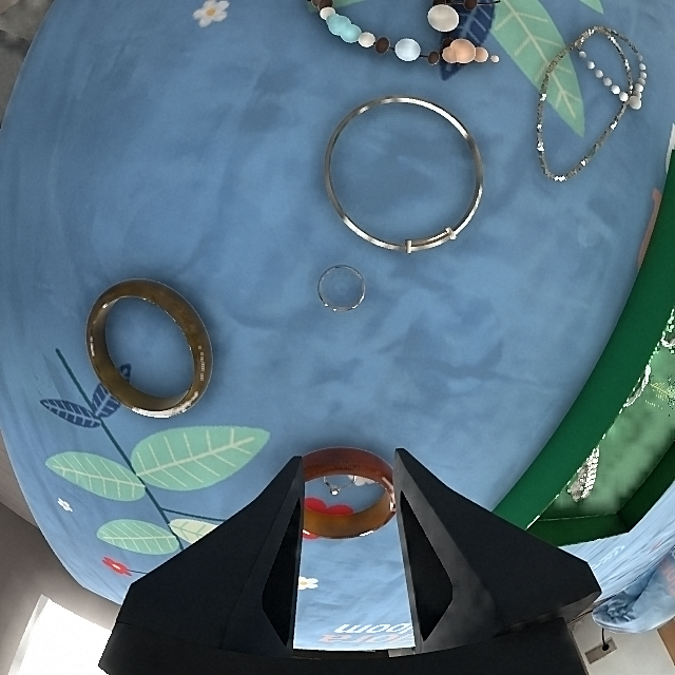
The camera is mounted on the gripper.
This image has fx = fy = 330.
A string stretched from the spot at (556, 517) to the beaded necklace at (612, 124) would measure 30.9 centimeters.
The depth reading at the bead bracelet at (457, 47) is 9.5 centimeters.
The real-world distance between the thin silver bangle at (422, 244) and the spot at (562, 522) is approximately 29.0 centimeters.
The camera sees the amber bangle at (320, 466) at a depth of 16.0 centimeters.
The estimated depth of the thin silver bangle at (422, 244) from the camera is 13.3 centimeters.
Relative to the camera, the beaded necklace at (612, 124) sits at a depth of 10.5 centimeters.
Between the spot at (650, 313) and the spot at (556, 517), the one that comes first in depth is the spot at (650, 313).
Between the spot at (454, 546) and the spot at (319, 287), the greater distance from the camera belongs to the spot at (319, 287).
